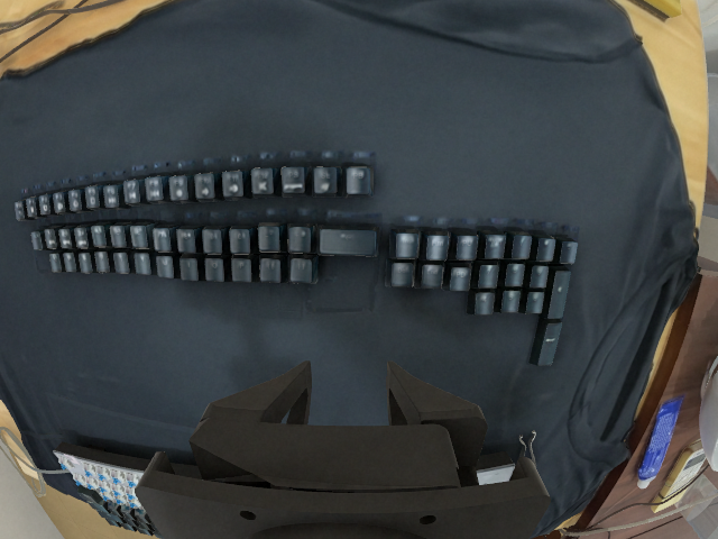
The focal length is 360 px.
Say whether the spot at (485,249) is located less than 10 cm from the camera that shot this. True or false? False
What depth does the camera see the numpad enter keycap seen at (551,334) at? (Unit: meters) 0.224 m
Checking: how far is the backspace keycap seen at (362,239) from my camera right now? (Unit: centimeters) 20.4 cm
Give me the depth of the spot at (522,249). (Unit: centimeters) 20.7 cm
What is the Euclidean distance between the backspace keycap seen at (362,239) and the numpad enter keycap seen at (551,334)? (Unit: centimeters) 14.7 cm
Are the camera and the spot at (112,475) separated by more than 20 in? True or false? False
